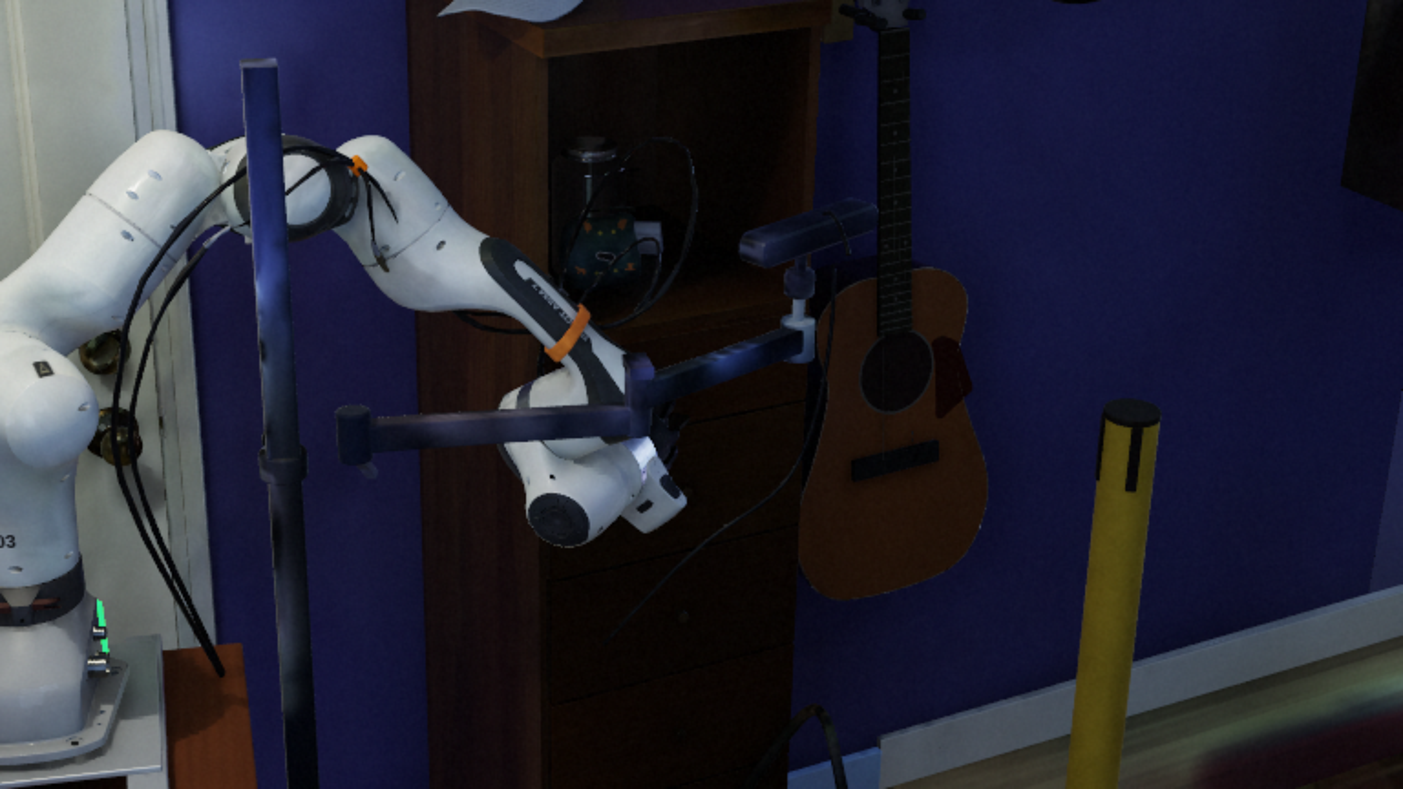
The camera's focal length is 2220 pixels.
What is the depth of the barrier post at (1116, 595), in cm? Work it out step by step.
Actual span ≈ 6.7 cm
Endpoints: (1085, 591), (1139, 598)
Span in pixels = √((1139 − 1085)² + (598 − 591)²) = 54 px
Distance = focal length × actual span / span in pixels = 2220 × 6.7 / 54 = 275.4 cm
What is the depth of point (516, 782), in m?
2.934
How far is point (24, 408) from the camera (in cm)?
204.8
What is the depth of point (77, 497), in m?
2.840
